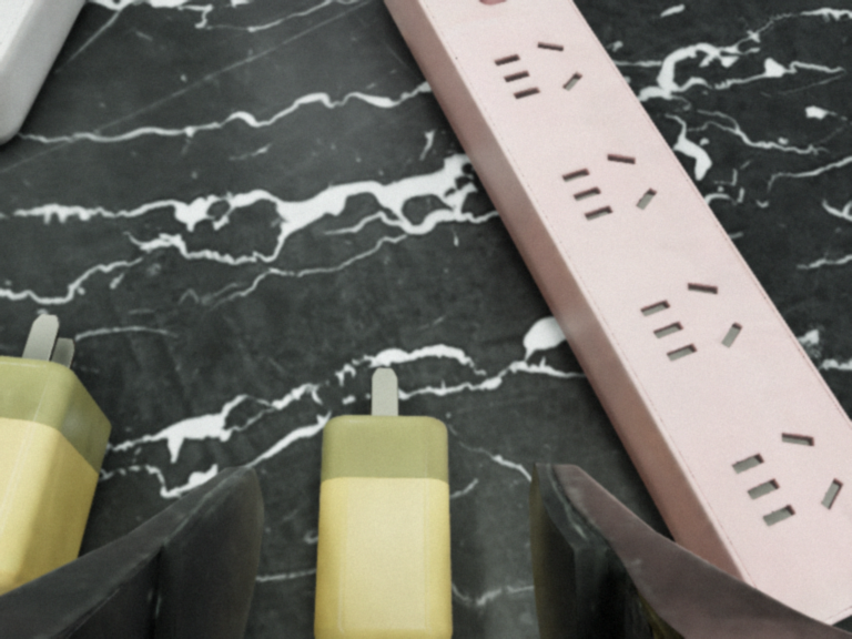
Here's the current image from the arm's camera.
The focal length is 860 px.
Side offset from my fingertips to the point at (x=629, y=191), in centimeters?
5.5 centimeters to the right
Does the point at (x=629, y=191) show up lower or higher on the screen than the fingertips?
higher
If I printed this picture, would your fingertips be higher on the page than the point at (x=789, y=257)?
no
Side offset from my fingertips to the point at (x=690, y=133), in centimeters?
8.4 centimeters to the right
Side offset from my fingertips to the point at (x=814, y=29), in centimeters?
13.4 centimeters to the right
